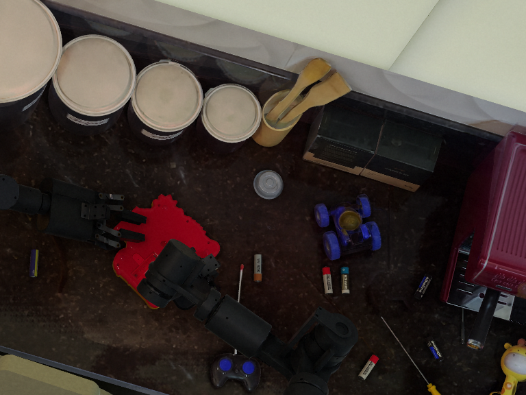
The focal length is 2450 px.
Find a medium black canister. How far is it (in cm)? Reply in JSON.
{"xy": [105, 83], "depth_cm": 436.0}
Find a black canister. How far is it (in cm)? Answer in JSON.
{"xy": [241, 118], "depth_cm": 442.5}
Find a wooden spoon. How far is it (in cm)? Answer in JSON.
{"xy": [309, 72], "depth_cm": 428.9}
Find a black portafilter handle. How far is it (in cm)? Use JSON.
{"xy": [492, 300], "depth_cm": 430.7}
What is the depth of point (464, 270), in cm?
447.8
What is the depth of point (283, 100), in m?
4.385
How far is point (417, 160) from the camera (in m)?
4.409
